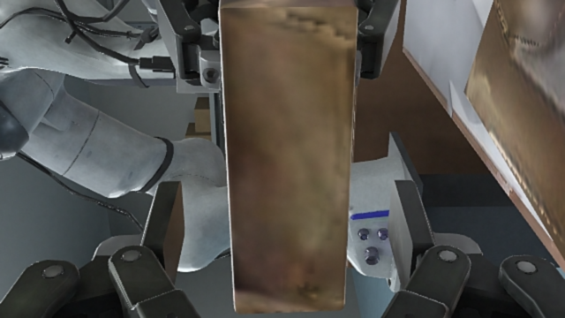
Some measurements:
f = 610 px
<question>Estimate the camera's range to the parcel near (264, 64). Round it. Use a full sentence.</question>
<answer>In camera coordinates, the parcel near (264, 64) has a depth of 8in.</answer>
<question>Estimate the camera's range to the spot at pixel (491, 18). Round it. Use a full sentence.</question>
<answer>In camera coordinates, the spot at pixel (491, 18) has a depth of 17in.</answer>
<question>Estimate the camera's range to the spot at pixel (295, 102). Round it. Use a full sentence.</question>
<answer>In camera coordinates, the spot at pixel (295, 102) has a depth of 8in.</answer>
